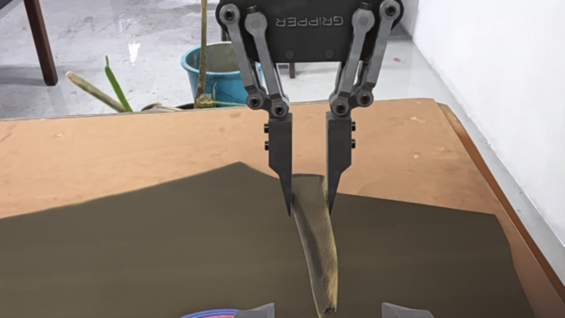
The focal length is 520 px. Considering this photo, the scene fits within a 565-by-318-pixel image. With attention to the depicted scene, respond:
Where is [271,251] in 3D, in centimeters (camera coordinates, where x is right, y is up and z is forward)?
(-0.8, -7.0, 39.8)

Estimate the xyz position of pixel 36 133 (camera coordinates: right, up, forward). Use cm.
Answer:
(-26.6, 2.8, 56.4)

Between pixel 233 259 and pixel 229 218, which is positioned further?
pixel 229 218

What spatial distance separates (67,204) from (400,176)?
0.297 meters

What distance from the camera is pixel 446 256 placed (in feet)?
1.268

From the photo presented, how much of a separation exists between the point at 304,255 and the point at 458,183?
16.4 cm

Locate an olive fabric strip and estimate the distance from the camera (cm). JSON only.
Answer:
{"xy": [303, 201], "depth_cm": 29.6}

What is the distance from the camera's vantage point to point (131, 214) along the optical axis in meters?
0.441

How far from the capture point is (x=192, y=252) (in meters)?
0.400

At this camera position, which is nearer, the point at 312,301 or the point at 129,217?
the point at 312,301

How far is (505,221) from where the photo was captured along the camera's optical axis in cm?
42.0

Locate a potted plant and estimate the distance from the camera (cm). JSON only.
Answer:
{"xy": [207, 102], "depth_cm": 181.7}

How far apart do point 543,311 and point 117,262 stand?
302 mm

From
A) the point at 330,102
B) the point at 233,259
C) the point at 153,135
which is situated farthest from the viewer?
the point at 153,135

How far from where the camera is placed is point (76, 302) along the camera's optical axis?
363 millimetres

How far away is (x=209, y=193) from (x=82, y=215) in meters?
0.108

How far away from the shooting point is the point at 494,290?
0.358m

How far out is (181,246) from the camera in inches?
15.98

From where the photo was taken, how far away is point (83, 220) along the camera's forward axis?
0.436m
